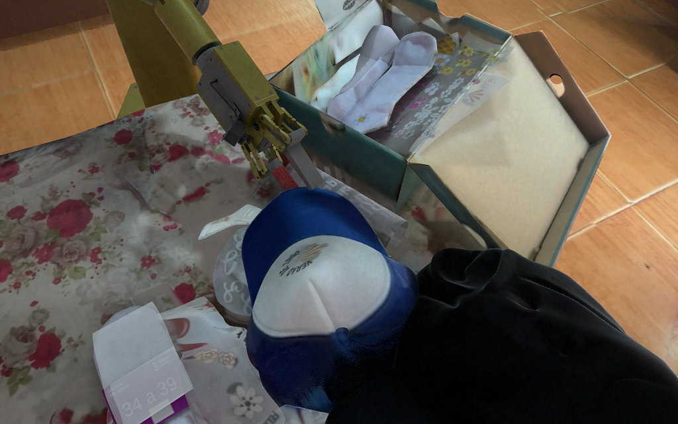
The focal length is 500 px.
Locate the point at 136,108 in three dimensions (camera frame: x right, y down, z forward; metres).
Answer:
(-0.596, -0.305, 1.471)

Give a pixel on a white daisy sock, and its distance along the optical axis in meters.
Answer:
(385, 45), 0.864 meters

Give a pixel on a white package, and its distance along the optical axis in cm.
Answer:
[137,364], 55.8 cm

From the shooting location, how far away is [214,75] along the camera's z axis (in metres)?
0.647

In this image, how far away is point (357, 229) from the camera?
25.55 inches

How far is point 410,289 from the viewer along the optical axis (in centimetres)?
57.2

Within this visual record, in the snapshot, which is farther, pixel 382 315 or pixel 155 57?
pixel 155 57

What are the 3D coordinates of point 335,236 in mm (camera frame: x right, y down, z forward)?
(-5, 30, 626)

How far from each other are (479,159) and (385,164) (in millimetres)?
142

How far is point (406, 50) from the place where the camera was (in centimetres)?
84.1

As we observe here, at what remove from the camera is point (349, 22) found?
0.826m

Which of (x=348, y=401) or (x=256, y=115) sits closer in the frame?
(x=348, y=401)

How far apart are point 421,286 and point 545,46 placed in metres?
0.482

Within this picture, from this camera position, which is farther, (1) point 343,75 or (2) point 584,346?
(1) point 343,75

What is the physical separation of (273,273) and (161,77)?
2.293 feet

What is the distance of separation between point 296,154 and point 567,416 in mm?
409

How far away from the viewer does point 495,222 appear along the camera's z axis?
2.270 ft

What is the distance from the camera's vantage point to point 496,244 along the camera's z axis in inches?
25.36

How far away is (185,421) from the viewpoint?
0.544 meters

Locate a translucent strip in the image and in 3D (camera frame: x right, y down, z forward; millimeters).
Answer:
(247,217), at (-133, 8, 728)
